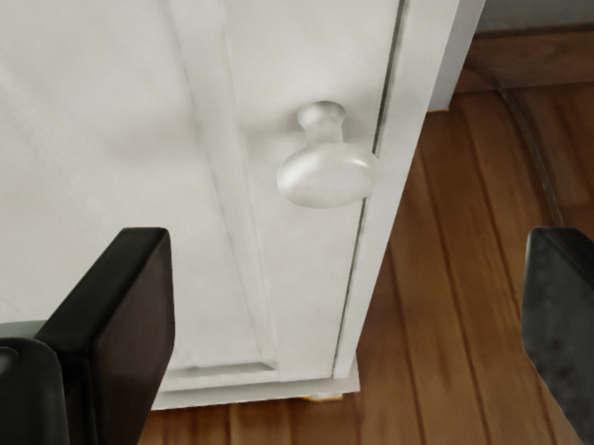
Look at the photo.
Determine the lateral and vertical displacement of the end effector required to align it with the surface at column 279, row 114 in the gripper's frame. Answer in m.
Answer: left: 0.014 m / up: 0.014 m
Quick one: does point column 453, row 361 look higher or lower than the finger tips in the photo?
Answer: lower
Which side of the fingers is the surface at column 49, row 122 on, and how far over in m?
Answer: left: 0.081 m
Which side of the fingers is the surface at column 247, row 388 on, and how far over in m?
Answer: left: 0.052 m
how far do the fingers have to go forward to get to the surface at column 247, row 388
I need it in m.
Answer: 0.332 m
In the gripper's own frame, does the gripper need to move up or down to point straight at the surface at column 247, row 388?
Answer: down
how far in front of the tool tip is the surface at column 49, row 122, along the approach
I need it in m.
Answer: 0.079 m
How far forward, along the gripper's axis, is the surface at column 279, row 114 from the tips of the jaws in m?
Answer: 0.073 m
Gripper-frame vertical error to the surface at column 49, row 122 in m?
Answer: up: 0.010 m
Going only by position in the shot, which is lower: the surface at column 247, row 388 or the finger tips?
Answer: the surface at column 247, row 388
